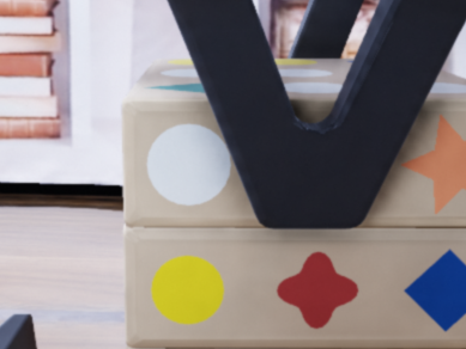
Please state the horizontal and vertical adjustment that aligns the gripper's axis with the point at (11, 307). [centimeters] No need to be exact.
14cm left and 24cm down
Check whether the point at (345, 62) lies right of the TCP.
Yep
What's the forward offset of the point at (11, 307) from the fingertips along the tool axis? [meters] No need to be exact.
~0.26m
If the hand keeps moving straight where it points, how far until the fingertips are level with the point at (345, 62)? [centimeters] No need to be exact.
~4cm
